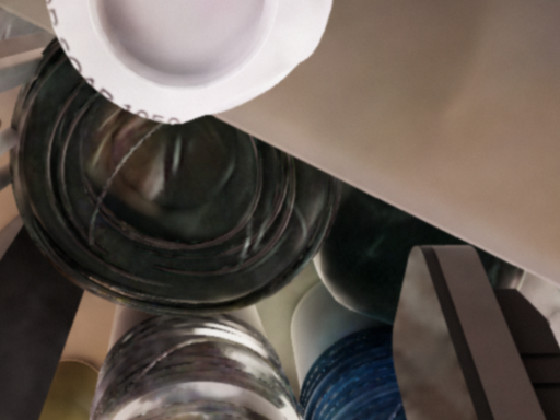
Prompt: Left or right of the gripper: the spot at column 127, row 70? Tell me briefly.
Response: Left.

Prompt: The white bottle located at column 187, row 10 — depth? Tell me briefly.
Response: 191 millimetres or so.

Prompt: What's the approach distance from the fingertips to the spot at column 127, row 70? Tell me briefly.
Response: Around 94 millimetres forward.

